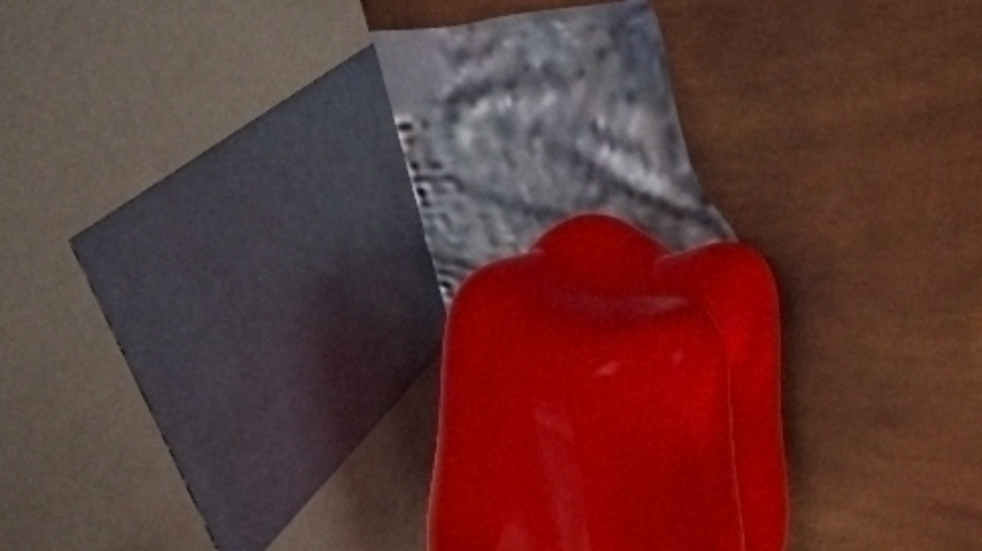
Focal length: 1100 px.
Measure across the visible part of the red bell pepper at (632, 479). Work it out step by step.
True span ≈ 4.8 cm
Opposite edges: (435, 461), (786, 494)
Span in pixels = √((786 − 435)² + (494 − 461)²) = 353 px
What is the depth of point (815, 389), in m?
0.160
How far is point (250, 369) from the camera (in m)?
0.138
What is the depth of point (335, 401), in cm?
15.4
